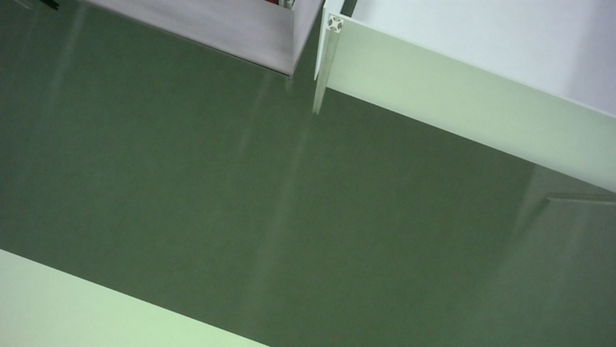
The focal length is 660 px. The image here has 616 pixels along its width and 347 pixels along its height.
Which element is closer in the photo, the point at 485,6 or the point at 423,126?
the point at 485,6

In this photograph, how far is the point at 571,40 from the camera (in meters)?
2.32

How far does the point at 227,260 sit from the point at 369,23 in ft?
4.36

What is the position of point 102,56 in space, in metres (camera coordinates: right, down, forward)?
(-0.956, -0.543, 3.065)

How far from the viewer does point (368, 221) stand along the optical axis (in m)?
3.07

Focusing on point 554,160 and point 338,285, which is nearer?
point 554,160

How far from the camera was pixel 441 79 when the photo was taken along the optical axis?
1.62 m

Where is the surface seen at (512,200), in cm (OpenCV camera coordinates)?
(95.3, 12.5, 307.7)

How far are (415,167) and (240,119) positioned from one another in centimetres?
84.6

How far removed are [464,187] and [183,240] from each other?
52.40 inches

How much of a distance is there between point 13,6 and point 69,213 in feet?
3.27

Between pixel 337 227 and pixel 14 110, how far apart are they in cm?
159.3

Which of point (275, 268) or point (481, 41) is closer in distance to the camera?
point (481, 41)

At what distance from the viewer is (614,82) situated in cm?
231.8

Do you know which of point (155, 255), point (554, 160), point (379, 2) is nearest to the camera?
point (554, 160)

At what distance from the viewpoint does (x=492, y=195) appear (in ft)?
10.09

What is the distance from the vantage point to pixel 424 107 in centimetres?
207.3

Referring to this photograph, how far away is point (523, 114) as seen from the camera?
1669 millimetres

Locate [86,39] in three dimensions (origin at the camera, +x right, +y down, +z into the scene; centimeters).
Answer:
(-102.8, -62.3, 306.5)

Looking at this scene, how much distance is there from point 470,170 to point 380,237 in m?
0.53

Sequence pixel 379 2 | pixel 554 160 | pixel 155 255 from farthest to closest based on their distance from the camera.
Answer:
pixel 155 255 → pixel 379 2 → pixel 554 160

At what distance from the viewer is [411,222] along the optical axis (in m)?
3.07

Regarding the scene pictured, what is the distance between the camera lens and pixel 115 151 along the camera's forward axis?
3060 mm
